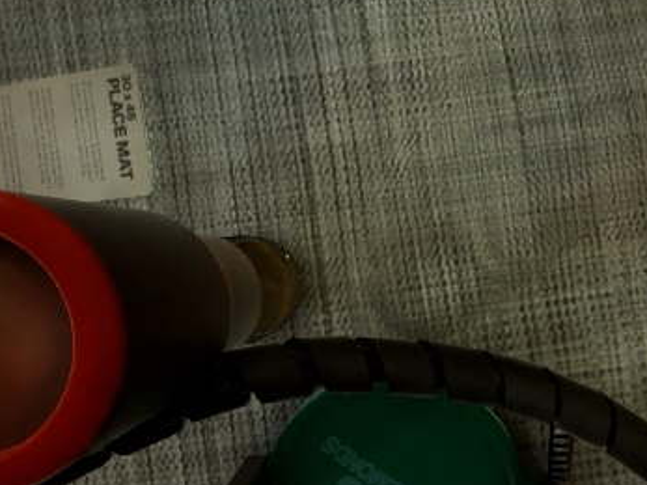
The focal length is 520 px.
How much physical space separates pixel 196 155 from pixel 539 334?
135 mm

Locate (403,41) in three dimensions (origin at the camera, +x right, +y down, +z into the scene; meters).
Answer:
(0.029, -0.070, 0.180)

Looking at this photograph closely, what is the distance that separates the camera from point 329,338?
10.5cm

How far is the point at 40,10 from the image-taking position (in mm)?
200

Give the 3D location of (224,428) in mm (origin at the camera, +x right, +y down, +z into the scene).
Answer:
(-33, 64, 189)

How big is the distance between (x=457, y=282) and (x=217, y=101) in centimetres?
10.5

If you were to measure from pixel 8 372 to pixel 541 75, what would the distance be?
0.17 m

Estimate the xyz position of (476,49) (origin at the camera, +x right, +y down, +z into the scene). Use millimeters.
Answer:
(54, -68, 176)

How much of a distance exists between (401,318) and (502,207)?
0.05 metres

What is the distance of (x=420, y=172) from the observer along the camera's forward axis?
0.585 ft

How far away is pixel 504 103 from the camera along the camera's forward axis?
174 mm

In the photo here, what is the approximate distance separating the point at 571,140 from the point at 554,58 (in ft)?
0.10

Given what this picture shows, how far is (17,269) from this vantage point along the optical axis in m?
0.07

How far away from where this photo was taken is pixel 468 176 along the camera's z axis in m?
0.17

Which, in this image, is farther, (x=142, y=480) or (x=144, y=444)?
(x=142, y=480)

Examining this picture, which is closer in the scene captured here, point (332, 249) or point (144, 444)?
point (144, 444)

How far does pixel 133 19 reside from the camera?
194 mm

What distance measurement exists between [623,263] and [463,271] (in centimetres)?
5.5

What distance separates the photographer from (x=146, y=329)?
0.235 ft

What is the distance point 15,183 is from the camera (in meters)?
0.20
